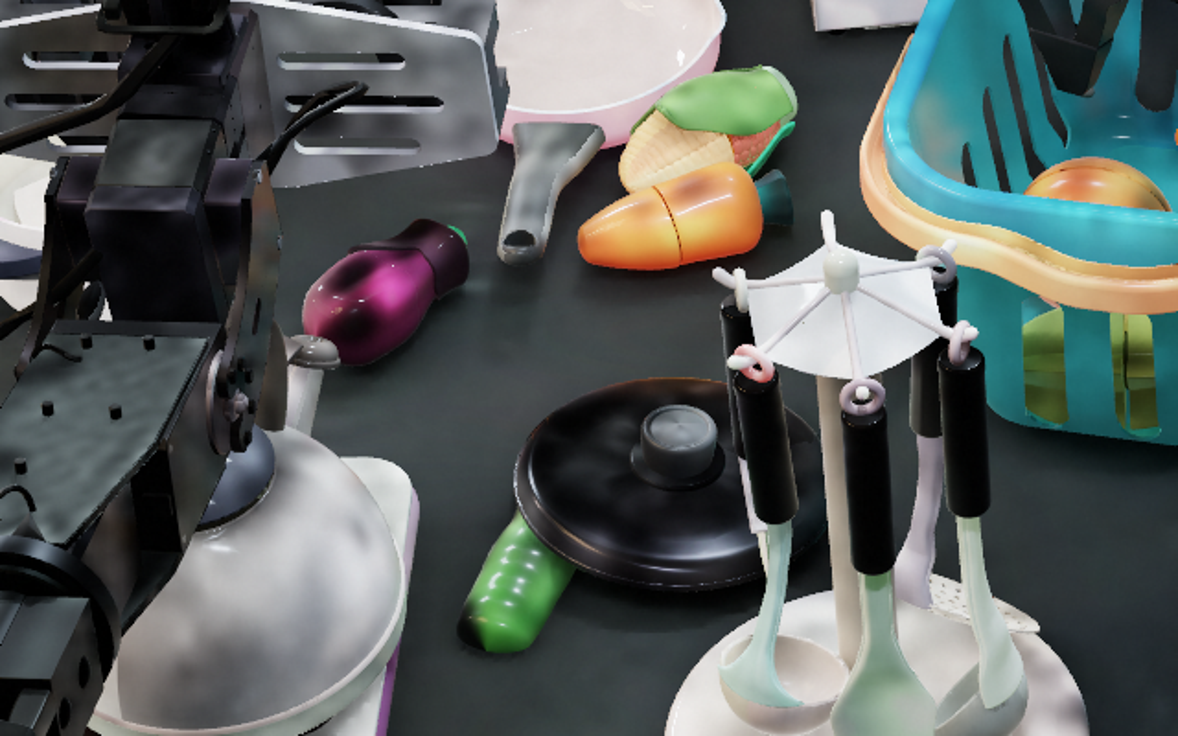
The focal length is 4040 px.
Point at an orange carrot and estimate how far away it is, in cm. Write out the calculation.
Position in the image: (639, 223)
Edges: (578, 240), (791, 195)
Apparent size = √((791 - 578)² + (240 - 195)²) = 218 px
Actual size ≈ 8.1 cm
Depth = focal length × actual size / apparent size = 4040 × 8.1 / 218 = 150.1 cm
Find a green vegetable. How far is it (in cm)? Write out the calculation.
Position in the image: (512, 595)
Edges: (482, 570), (551, 610)
Apparent size = √((551 - 482)² + (610 - 570)²) = 80 px
Actual size ≈ 2.8 cm
Depth = focal length × actual size / apparent size = 4040 × 2.8 / 80 = 141.4 cm
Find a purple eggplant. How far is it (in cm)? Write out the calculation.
Position in the image: (435, 264)
Edges: (349, 249), (420, 321)
Apparent size = √((420 - 349)² + (321 - 249)²) = 101 px
Actual size ≈ 3.8 cm
Depth = focal length × actual size / apparent size = 4040 × 3.8 / 101 = 152.0 cm
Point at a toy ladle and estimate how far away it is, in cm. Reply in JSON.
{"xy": [799, 678], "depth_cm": 129.4}
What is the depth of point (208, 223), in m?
1.03
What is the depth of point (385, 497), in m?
1.39
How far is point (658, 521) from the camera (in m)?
1.39
